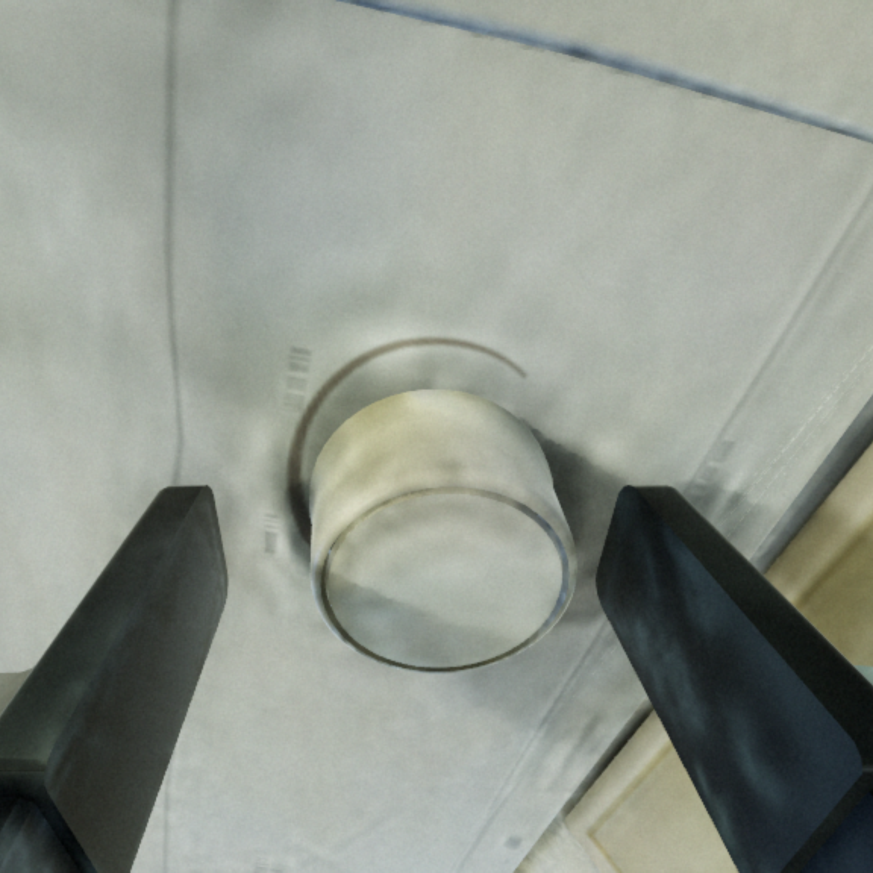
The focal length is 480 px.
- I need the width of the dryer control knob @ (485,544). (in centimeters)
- 3.2cm.
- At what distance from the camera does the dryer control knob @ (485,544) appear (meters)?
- 0.059m.
